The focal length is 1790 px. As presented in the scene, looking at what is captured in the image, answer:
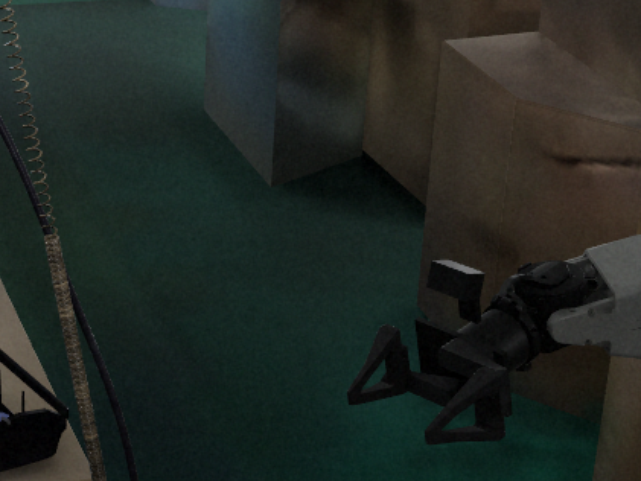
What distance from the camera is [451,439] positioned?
1.53 m

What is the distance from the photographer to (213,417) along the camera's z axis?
11.317ft

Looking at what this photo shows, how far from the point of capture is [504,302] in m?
1.62

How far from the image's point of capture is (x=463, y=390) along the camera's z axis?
152.2 centimetres

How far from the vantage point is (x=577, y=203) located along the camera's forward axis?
3.42 m

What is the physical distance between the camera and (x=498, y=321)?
5.259ft

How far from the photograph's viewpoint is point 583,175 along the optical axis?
3395 mm
